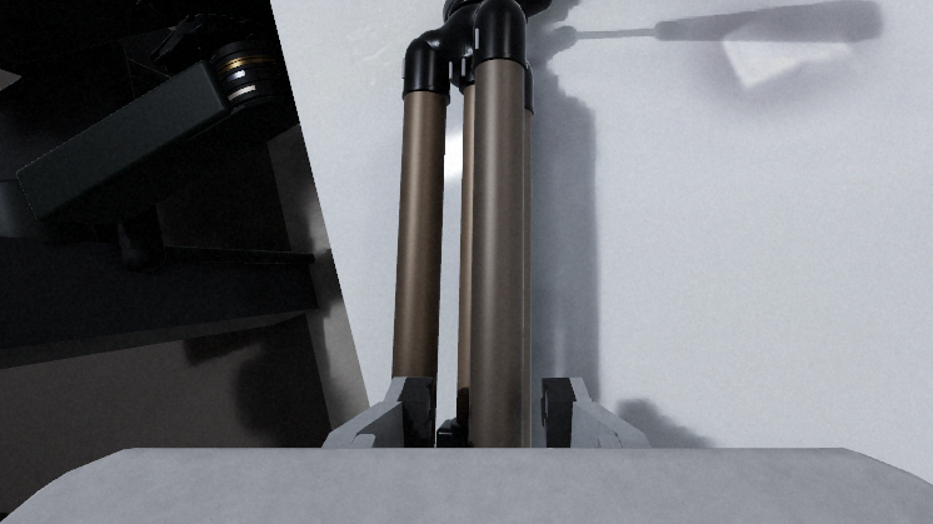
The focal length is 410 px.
Determine whether point <438, 251> is within 3 centimetres of the end-effector fingertips.
Answer: no
Compute the displacement from the fingertips to point <475, 49> in the end-effector frame.
Answer: left by 0.5 centimetres, then up by 12.8 centimetres, then forward by 3.9 centimetres
